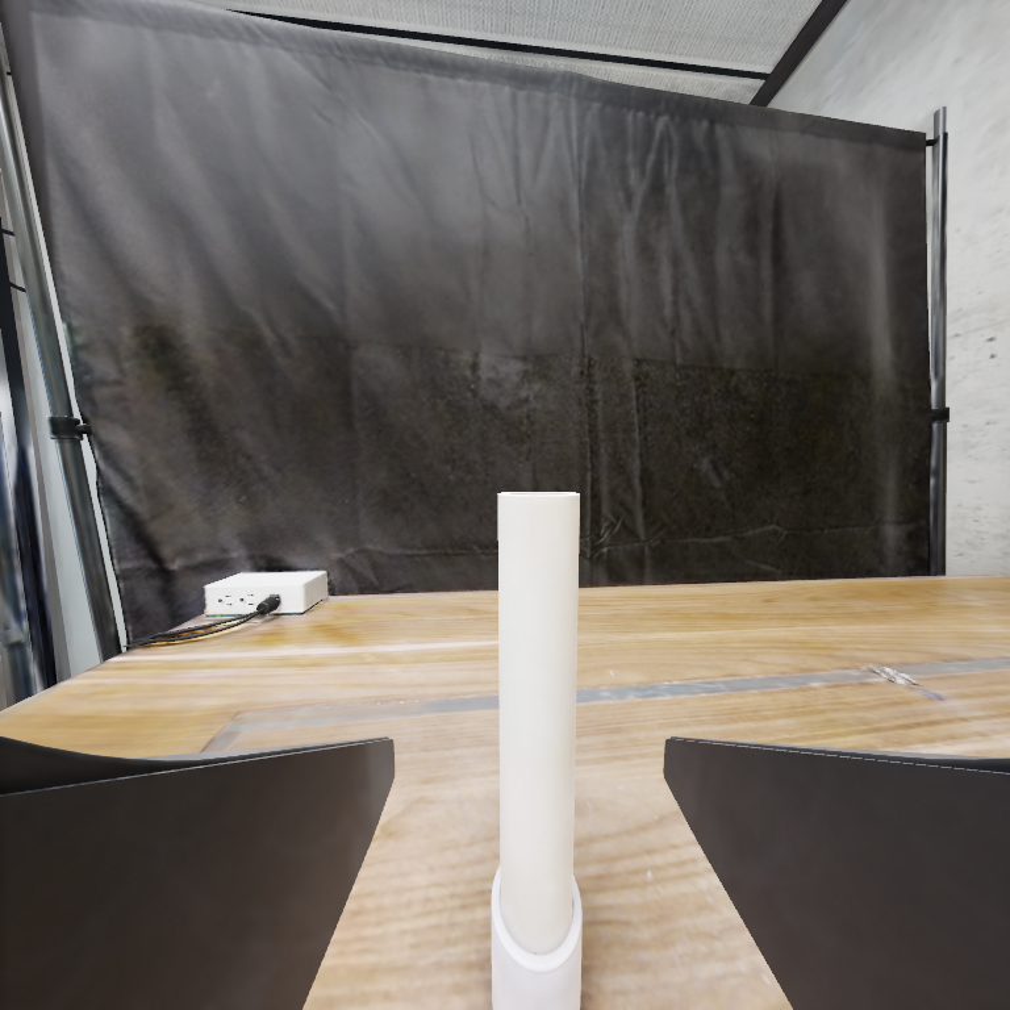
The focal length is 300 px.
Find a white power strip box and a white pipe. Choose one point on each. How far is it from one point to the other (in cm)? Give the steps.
White power strip box: at (230, 601), depth ≈ 43.1 cm
White pipe: at (545, 553), depth ≈ 8.7 cm
Offset in the image plane ≈ 42.9 cm
Depth offset = 43.1 − 8.7 = 34.4 cm
Total distance = √(offset in the image plane² + depth offset²) = √(42.9² + 34.4²) = 55.0 cm
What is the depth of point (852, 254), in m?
0.572
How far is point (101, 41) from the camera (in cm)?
41.2
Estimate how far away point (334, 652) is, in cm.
34.4
